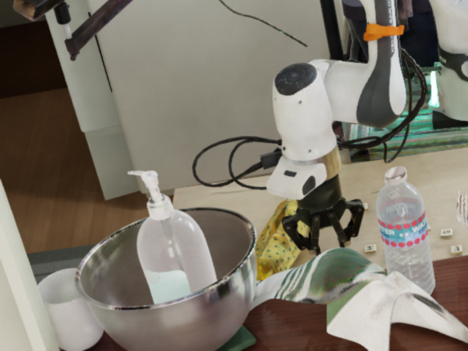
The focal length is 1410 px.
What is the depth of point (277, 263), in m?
2.32
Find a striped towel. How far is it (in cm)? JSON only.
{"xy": [348, 278], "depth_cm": 187.2}
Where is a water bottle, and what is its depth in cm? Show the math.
Pixel: (403, 252)
Endpoints: (382, 241), (427, 234)
Span in pixels = √((427 − 382)² + (241 − 234)²) = 46 px
True span ≈ 6.3 cm
Distance = focal length × true span ÷ span in pixels = 1410 × 6.3 ÷ 46 = 193.1 cm
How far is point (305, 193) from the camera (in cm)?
219.4
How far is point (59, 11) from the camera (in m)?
2.33
